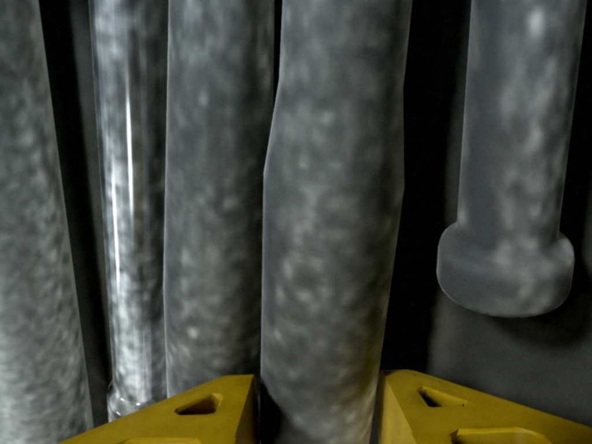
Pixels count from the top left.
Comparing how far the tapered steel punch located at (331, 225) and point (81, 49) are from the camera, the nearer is the tapered steel punch located at (331, 225).
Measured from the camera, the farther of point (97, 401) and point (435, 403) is point (97, 401).
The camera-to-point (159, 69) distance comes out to 8.1 centimetres.
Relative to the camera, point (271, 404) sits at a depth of 8.9 centimetres.
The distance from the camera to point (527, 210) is 6.4 centimetres.
